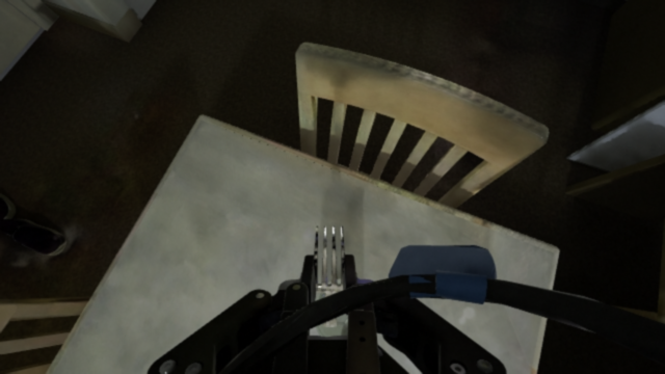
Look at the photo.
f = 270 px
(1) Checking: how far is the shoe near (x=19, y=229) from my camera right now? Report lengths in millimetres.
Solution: 1192
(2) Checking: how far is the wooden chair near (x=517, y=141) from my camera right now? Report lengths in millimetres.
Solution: 422
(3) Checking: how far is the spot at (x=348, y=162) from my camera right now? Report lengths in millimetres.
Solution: 1337
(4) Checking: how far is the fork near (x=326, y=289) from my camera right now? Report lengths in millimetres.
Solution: 192
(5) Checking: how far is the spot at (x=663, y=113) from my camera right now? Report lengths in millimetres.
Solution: 964
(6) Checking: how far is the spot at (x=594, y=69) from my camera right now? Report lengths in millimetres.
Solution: 1441
